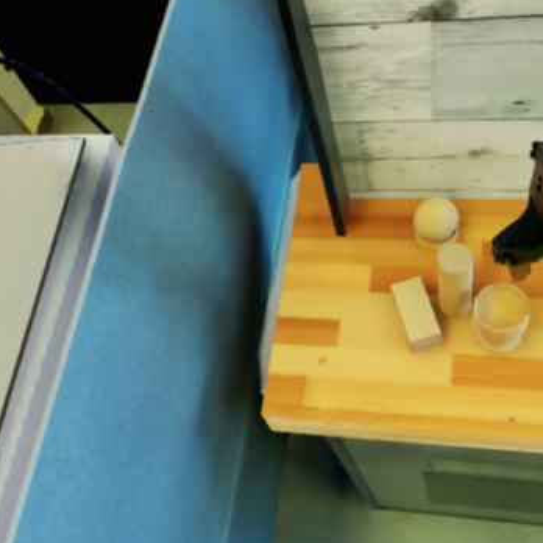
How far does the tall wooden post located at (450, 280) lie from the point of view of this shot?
approx. 0.596 meters
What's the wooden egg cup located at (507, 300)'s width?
approx. 0.046 meters
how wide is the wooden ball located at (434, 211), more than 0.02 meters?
yes
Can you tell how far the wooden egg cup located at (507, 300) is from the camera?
approx. 0.615 meters
